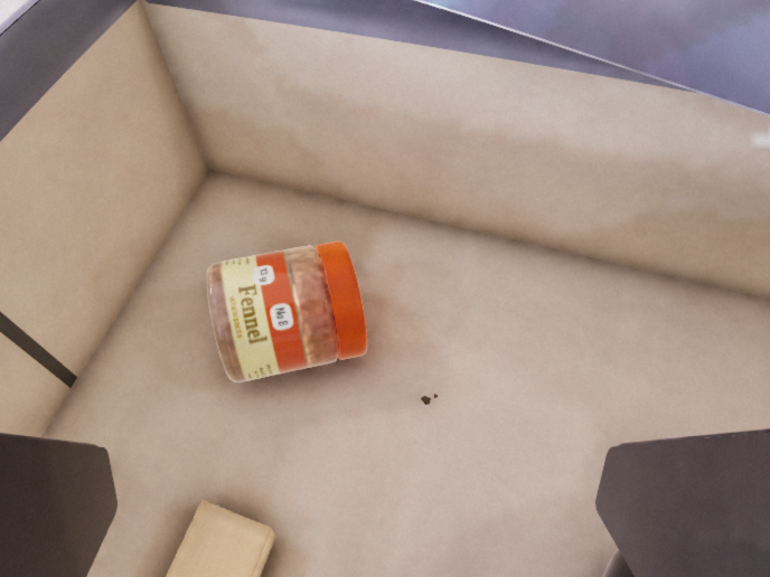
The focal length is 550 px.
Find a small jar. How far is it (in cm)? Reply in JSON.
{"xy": [264, 325], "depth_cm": 18.5}
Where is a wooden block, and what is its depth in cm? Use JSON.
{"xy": [216, 558], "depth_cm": 17.1}
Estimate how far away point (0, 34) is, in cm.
15.6
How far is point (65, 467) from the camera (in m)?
0.07
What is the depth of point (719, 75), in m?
0.13
